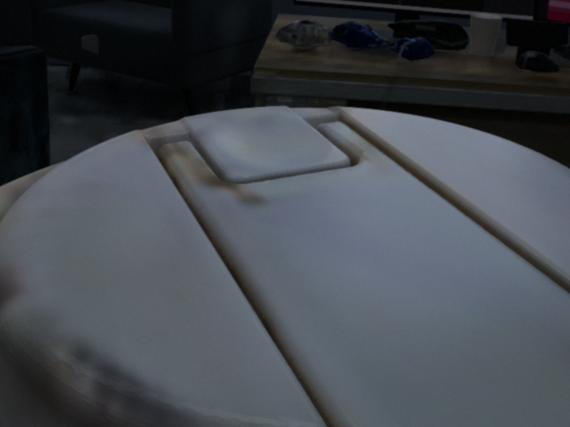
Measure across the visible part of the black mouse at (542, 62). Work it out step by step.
Physical span ≈ 8.0 cm
Edges: (519, 58), (557, 65)
Span in pixels = √((557 − 519)² + (65 − 58)²) = 39 px
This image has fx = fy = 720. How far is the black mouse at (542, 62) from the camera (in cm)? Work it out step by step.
Distance from the camera = focal length × physical span ÷ span in pixels = 720 × 8.0 ÷ 39 = 147.7 cm
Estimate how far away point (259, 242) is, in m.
0.06
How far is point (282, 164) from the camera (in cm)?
7.0
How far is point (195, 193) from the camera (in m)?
0.06
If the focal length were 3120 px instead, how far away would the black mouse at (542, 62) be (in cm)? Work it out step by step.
Distance from the camera = focal length × physical span ÷ span in pixels = 3120 × 8.0 ÷ 39 = 640.0 cm
